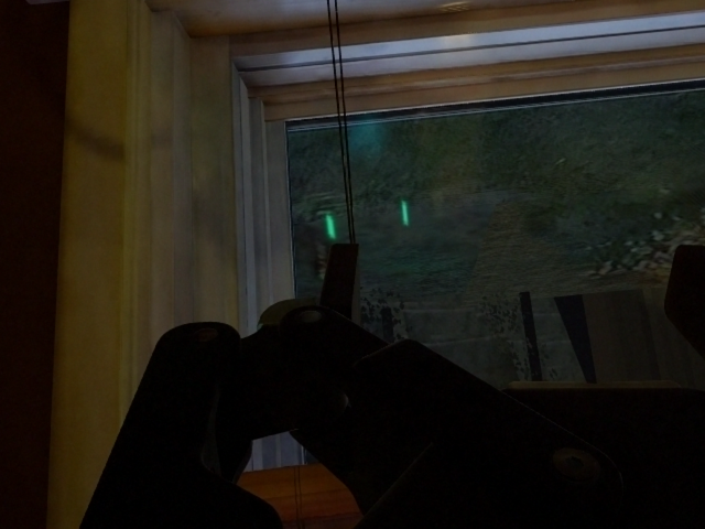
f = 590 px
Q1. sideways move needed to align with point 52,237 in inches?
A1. 9.5in left.

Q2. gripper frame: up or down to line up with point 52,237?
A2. Down.

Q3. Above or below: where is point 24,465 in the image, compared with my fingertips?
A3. Below.

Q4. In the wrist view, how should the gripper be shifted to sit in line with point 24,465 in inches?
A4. 9.5in left, then 6.8in down.

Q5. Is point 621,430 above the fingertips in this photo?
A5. No.

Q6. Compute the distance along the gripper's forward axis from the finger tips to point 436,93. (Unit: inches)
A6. 14.4in.

